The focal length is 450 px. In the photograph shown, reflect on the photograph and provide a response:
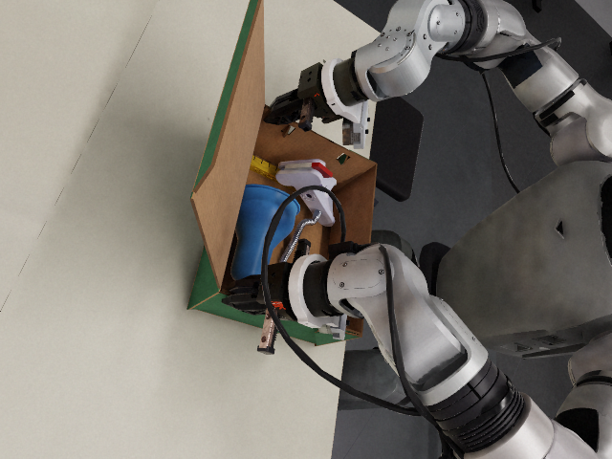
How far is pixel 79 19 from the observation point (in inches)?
22.81

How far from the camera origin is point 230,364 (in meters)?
0.54

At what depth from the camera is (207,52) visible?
0.67 metres

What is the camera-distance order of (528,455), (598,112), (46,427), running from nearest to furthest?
1. (528,455)
2. (46,427)
3. (598,112)

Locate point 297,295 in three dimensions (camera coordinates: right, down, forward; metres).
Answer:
(-0.007, 0.056, 0.380)

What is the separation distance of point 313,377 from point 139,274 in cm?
25.9

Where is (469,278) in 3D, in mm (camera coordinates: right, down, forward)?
(229, 69, 630)

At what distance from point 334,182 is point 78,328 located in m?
0.38

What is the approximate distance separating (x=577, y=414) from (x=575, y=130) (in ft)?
1.15

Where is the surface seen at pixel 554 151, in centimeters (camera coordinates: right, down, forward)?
(32.7, -10.3, 59.2)

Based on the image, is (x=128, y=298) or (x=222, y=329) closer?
(x=128, y=298)

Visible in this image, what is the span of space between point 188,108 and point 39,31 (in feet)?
0.63

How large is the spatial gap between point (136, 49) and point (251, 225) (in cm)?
29.8

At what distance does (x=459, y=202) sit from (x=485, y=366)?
6.572 feet

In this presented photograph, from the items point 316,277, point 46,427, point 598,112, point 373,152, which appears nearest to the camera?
point 316,277

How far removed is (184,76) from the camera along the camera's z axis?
63.7 centimetres

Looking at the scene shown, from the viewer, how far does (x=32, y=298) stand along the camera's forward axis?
454 millimetres

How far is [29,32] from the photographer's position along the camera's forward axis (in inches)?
21.22

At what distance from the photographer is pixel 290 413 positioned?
1.841 feet

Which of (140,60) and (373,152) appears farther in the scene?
(373,152)

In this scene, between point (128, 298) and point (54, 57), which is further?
point (54, 57)

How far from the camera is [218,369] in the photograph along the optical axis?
53.1 cm

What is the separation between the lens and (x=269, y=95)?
0.71m
